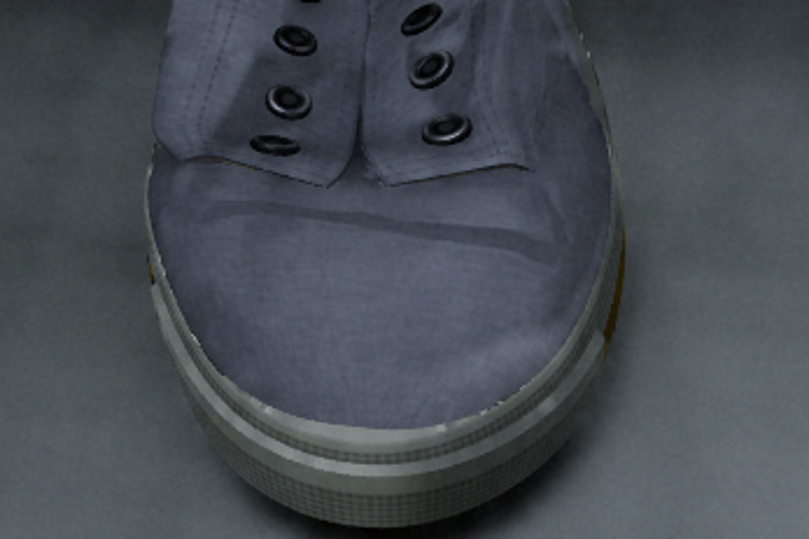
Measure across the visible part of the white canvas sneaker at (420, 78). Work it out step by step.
True span ≈ 9.0 cm
Edge pixels: (159, 78), (596, 78)
Span in pixels = 596 - 159 = 437 px
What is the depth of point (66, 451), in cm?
21.7
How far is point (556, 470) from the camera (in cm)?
21.1
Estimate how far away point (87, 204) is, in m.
0.257
